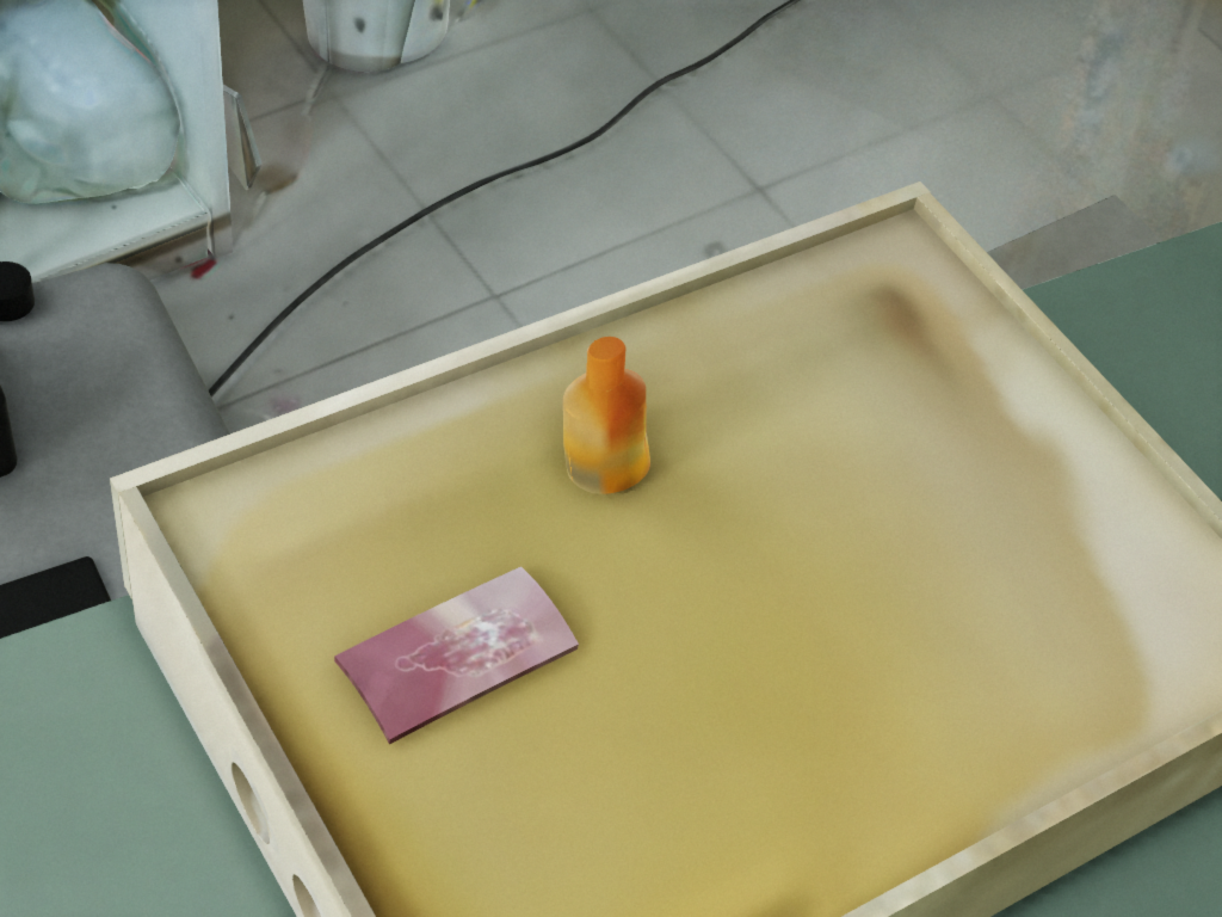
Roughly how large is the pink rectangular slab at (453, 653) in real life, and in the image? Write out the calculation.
Actual span ≈ 6.5 cm
Opposite edges: (363, 699), (553, 603)
Span in pixels = √((553 - 363)² + (699 - 603)²) = 213 px
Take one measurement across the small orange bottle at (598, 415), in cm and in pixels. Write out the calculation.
Actual span ≈ 2.5 cm
Opposite edges: (563, 418), (646, 412)
Span in pixels = √((646 - 563)² + (418 - 412)²) = 83 px
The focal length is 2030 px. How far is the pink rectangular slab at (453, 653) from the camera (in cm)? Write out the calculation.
Distance from the camera = focal length · actual span / span in pixels = 2030 · 6.5 / 213 = 61.9 cm
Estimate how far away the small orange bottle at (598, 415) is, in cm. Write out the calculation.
Distance from the camera = focal length · actual span / span in pixels = 2030 · 2.5 / 83 = 61.1 cm
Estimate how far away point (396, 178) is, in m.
1.96
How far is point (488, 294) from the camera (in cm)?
188.0
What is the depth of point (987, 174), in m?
2.06
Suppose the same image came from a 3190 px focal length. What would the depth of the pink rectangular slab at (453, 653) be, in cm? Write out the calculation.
Distance from the camera = focal length · actual span / span in pixels = 3190 · 6.5 / 213 = 97.3 cm
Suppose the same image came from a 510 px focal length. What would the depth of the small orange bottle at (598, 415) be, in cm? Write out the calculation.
Distance from the camera = focal length · actual span / span in pixels = 510 · 2.5 / 83 = 15.4 cm
